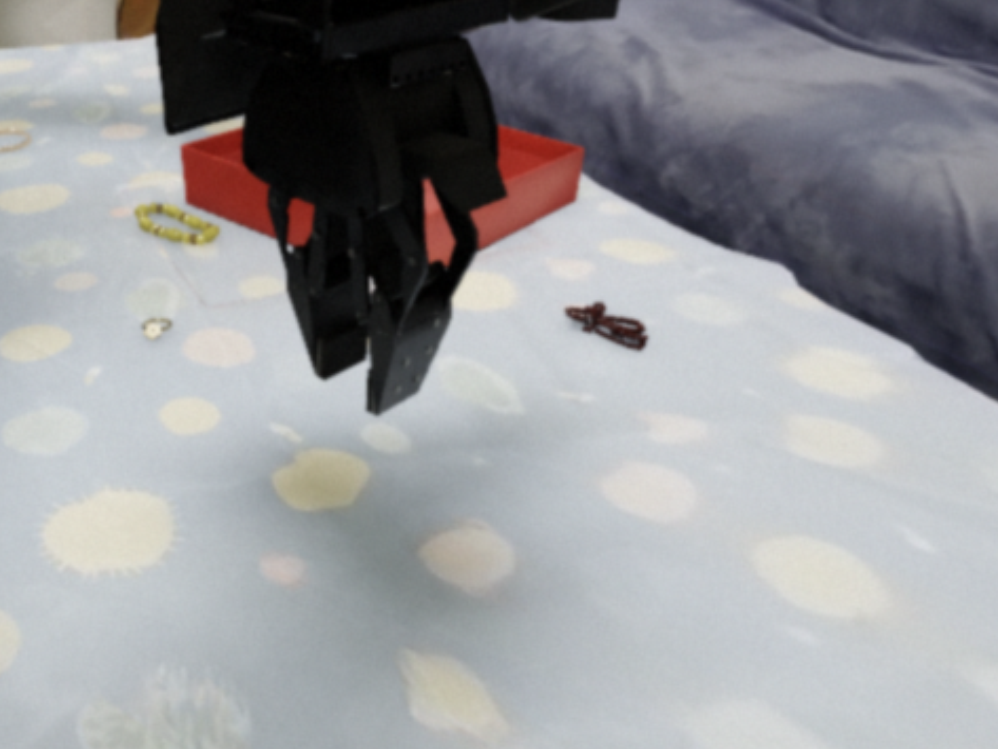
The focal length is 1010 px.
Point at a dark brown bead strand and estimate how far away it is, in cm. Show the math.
Location: (589, 313)
Edge pixels: (568, 308), (647, 336)
Size in pixels = sqrt((647 - 568)^2 + (336 - 308)^2) = 84 px
Actual size: about 5.7 cm
Depth = focal length * actual size / size in pixels = 1010 * 5.7 / 84 = 68.5 cm
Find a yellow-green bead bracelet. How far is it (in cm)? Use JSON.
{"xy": [188, 237], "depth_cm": 77.2}
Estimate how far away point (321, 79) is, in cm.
34.0
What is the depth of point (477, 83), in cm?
37.5
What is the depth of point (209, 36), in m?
0.370
